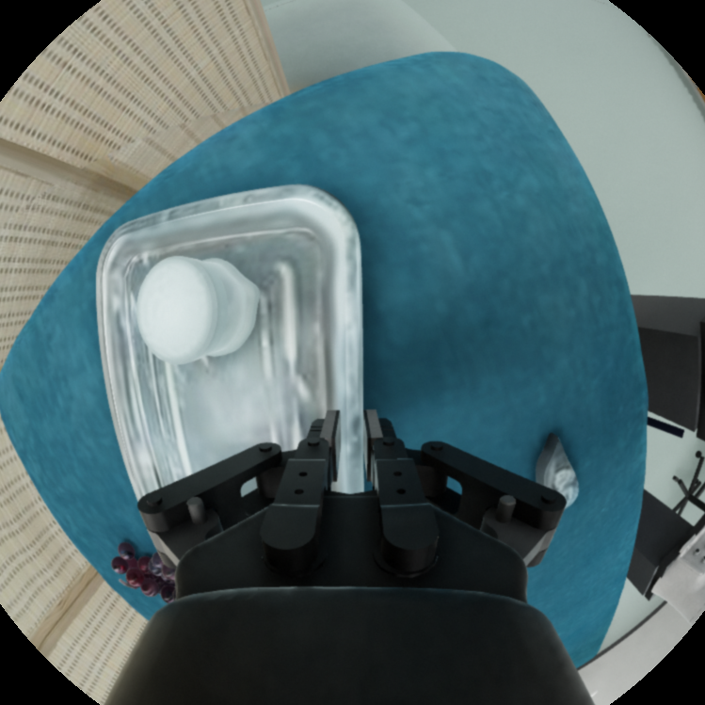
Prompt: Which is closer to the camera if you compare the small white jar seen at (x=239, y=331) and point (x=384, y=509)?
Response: Point (x=384, y=509).

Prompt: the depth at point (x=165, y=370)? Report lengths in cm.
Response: 17.7cm.

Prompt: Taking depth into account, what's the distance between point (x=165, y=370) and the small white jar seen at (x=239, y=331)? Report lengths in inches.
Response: 2.9in.

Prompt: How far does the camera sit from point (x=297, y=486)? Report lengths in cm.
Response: 7.6cm.

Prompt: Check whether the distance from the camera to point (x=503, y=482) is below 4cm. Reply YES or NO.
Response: NO.

